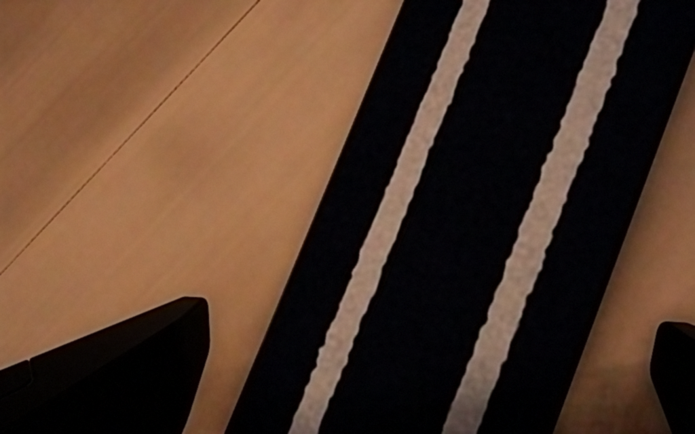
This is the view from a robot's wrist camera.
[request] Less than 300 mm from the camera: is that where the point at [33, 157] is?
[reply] Yes
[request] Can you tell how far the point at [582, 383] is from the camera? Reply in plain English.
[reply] The depth at the point at [582, 383] is 127 mm.
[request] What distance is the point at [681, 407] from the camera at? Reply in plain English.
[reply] The picture puts the point at [681, 407] at a depth of 96 mm.
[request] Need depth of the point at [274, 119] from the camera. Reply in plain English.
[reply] The picture puts the point at [274, 119] at a depth of 156 mm.
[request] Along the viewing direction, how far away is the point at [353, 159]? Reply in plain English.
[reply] From the lens, the point at [353, 159] is about 112 mm away.
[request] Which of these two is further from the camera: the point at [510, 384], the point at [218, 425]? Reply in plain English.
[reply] Ranking the point at [510, 384] and the point at [218, 425] by depth, the farther comes out as the point at [218, 425].
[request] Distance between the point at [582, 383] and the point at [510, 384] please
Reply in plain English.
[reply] A straight line from the point at [582, 383] to the point at [510, 384] would be 37 mm long.
